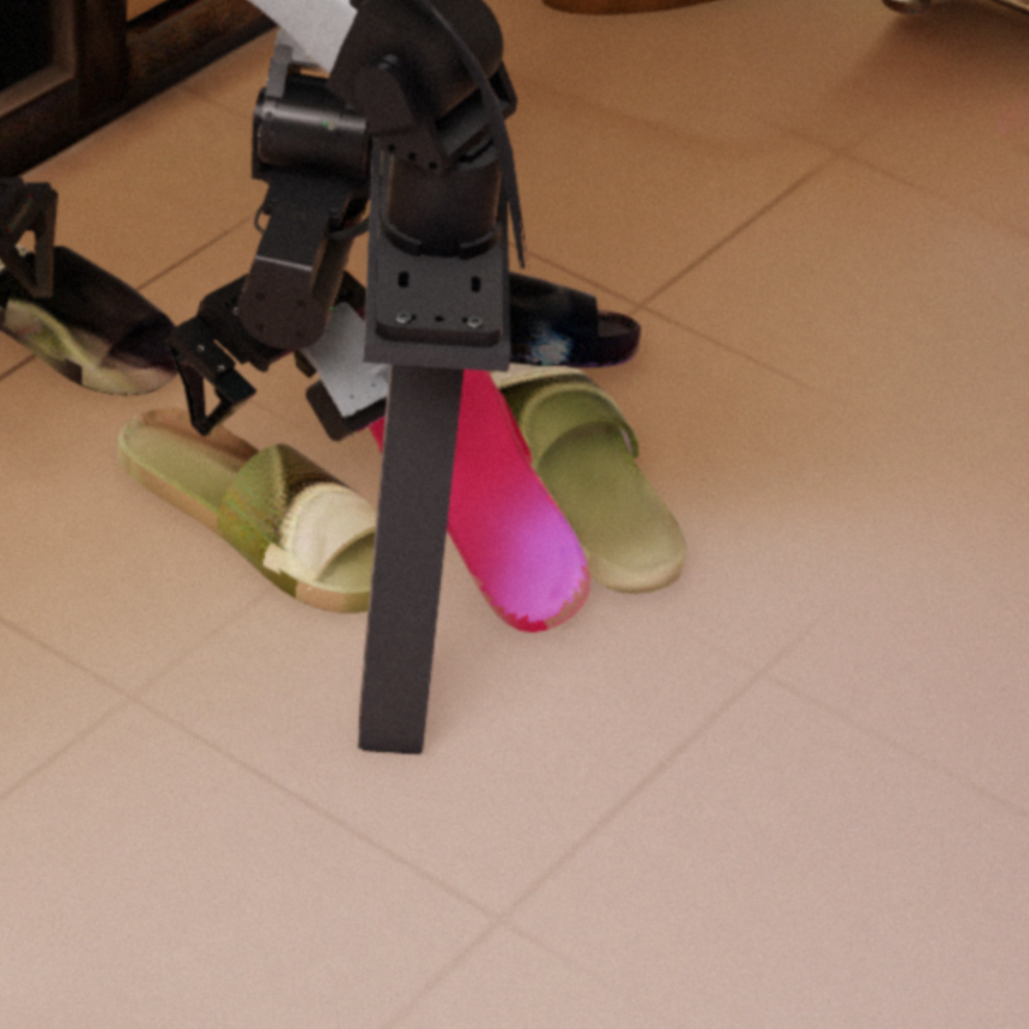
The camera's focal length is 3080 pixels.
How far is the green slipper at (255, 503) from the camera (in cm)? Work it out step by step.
True size ≈ 8.0 cm
Opposite edges: (227, 542), (296, 449)
Size in the image = √((296 − 227)² + (542 − 449)²) = 116 px
Distance = focal length × true size / size in the image = 3080 × 8.0 / 116 = 212.4 cm
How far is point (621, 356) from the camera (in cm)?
228.5
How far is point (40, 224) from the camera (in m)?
2.060
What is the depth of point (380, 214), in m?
1.747
